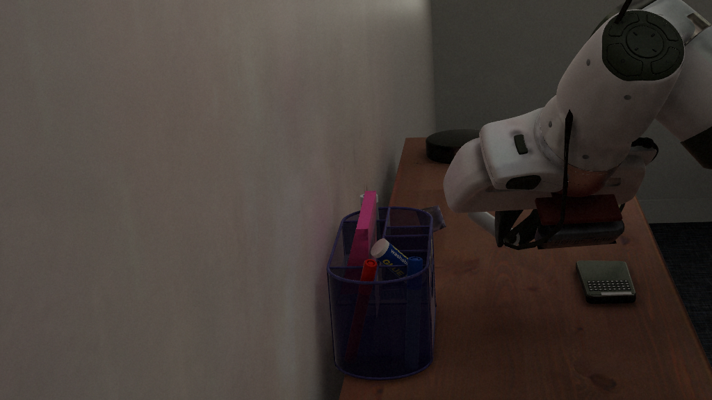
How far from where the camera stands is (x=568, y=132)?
90.5 cm

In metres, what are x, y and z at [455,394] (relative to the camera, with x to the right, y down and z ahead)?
(0.095, 0.187, 0.990)

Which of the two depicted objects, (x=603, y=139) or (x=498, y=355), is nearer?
(x=603, y=139)

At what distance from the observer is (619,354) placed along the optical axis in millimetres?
1045

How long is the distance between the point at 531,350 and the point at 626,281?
18.6 cm

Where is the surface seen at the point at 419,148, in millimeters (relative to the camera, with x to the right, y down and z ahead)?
(111, -90, 1807)

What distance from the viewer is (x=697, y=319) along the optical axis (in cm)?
276.0

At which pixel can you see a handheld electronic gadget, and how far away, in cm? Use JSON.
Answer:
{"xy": [596, 288], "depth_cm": 117.1}

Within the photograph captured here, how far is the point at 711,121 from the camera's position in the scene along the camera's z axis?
90.4 centimetres

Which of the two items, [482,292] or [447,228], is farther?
[447,228]

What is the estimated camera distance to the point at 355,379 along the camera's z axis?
1031 mm

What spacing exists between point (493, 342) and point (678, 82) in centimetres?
33.9

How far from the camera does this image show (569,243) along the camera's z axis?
99.2 centimetres

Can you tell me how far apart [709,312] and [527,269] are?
1.713 metres

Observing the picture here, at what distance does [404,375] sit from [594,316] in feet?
0.794

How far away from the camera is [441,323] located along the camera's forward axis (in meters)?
1.138

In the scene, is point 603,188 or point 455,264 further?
point 455,264

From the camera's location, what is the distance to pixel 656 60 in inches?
33.41
